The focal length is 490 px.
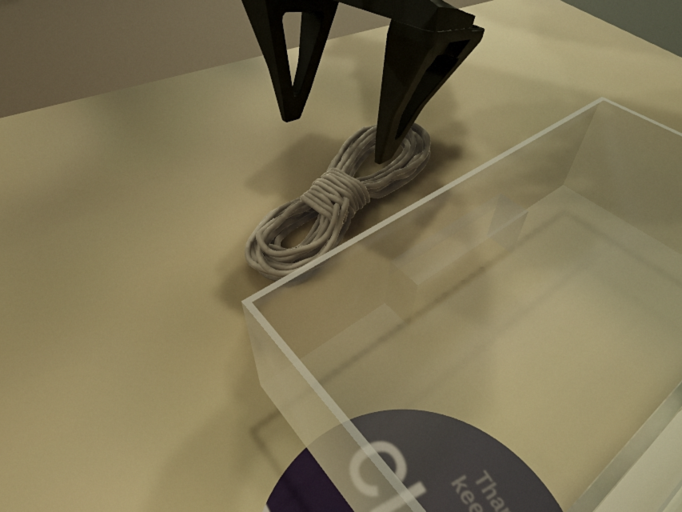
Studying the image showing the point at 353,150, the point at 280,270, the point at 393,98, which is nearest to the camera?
the point at 393,98

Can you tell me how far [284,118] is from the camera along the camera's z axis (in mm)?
287

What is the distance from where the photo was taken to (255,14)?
245 mm

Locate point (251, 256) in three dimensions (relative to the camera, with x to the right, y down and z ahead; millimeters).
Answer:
(-48, 0, 262)

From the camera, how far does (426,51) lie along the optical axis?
202mm

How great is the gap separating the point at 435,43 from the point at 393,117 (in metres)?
0.043

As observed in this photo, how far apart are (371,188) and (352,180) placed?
13 mm

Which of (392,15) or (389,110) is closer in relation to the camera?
(392,15)

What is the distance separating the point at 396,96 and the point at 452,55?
0.133ft

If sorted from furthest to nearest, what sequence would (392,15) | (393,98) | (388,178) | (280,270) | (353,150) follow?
(353,150), (388,178), (280,270), (393,98), (392,15)

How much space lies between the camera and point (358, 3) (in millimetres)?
209

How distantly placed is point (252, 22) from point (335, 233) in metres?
0.116

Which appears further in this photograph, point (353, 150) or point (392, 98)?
point (353, 150)

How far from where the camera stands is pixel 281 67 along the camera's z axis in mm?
264

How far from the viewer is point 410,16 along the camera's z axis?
0.654 feet

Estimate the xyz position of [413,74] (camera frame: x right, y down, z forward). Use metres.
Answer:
(0.031, -0.078, 0.213)

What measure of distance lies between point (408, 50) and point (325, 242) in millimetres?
107

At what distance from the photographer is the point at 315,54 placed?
0.284 m

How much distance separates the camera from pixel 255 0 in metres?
0.238

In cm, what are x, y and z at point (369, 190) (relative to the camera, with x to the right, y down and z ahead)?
(1.7, -4.0, 29.6)

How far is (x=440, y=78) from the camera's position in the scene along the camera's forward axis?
0.822 feet
